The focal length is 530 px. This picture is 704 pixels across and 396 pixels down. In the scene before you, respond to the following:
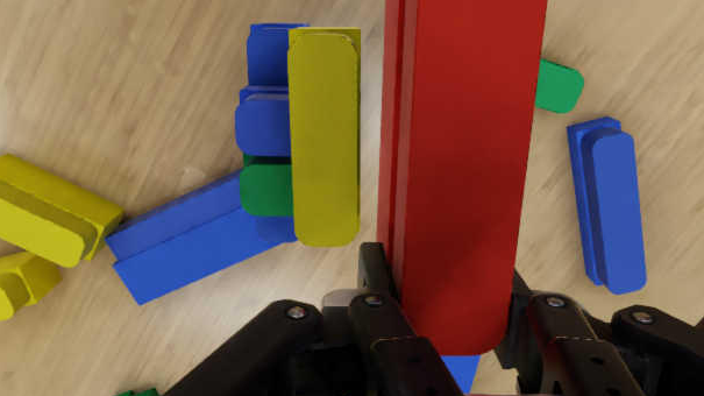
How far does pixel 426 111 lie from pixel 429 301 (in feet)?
0.16

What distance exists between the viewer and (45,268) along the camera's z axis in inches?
16.53

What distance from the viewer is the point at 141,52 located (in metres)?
0.38

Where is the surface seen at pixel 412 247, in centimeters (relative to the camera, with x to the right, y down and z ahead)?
(1.5, 1.2, 13.0)

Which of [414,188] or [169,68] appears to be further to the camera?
[169,68]

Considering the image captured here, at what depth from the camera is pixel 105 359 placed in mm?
463

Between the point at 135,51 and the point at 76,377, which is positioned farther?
the point at 76,377

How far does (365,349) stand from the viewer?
0.11 meters

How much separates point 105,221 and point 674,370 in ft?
1.21

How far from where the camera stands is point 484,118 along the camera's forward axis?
12.1 cm

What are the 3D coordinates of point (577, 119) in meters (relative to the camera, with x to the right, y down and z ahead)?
(0.167, -0.058, 0.393)

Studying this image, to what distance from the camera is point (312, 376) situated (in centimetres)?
11.8

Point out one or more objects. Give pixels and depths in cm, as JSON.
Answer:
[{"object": "yellow block", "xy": [338, 132], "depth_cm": 22.2}, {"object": "blue long block", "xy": [201, 249], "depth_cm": 39.4}]

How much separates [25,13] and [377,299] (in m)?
0.37

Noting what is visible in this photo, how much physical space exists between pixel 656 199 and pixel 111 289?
0.44 m

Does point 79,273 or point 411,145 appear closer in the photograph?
point 411,145

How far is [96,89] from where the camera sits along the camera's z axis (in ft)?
1.27

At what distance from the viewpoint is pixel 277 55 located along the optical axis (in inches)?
11.21
